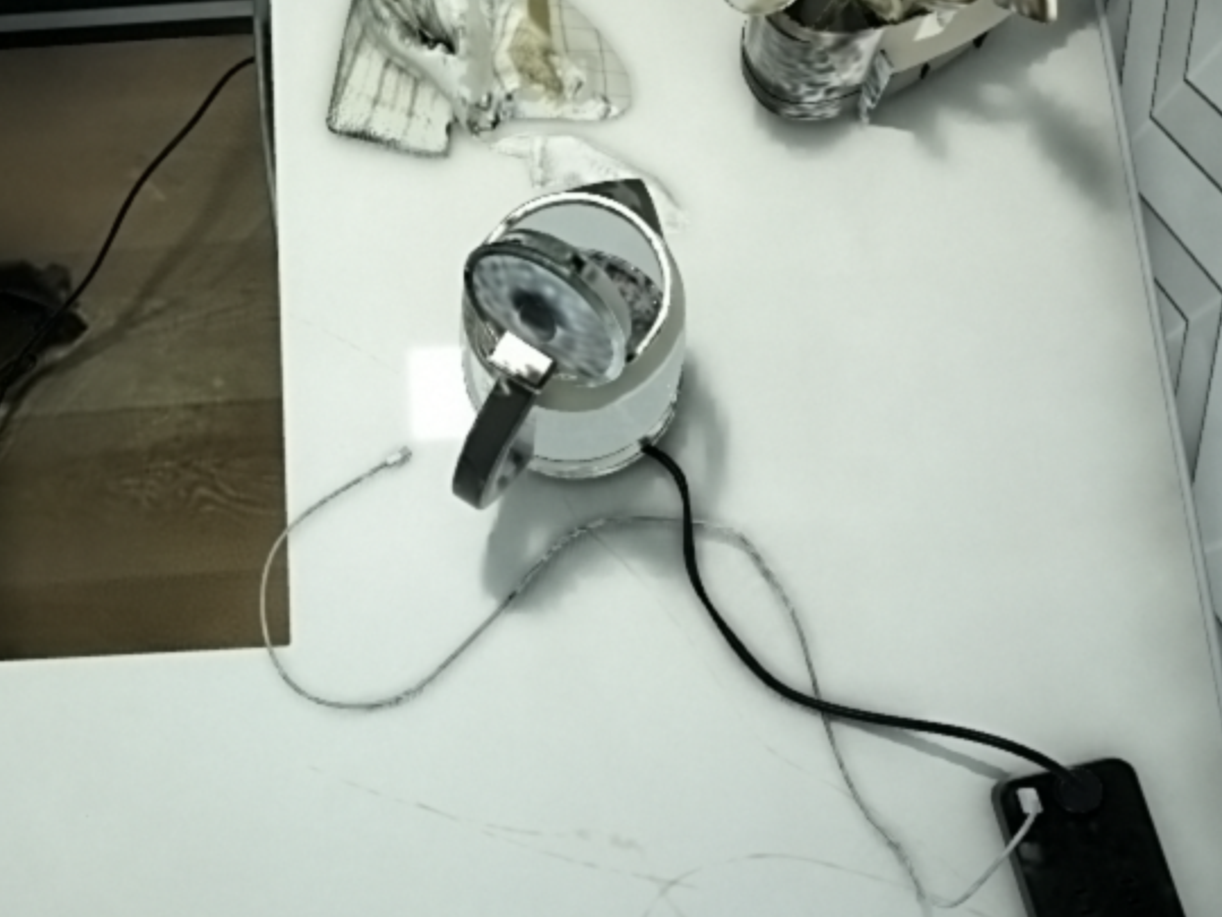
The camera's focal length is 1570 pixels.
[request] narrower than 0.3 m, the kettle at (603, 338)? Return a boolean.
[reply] True
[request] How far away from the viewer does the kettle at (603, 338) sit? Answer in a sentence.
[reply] It's roughly 0.871 m from the lens.
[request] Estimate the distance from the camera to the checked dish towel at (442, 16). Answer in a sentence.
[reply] It's roughly 1.205 m from the lens.
